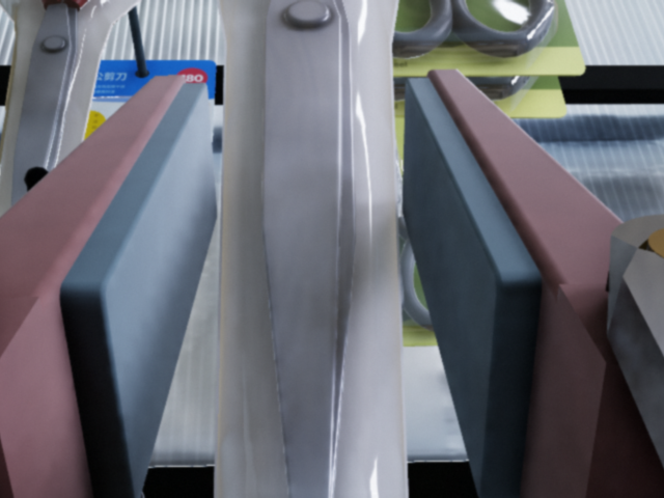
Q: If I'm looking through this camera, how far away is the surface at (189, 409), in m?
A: 0.421 meters
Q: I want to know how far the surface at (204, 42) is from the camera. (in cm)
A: 58.6 centimeters
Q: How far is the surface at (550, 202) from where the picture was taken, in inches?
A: 2.5 inches
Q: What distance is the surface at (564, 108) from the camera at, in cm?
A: 27.0 centimeters
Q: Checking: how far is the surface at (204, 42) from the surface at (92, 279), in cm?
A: 55.7 centimeters
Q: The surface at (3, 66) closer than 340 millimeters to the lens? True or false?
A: False
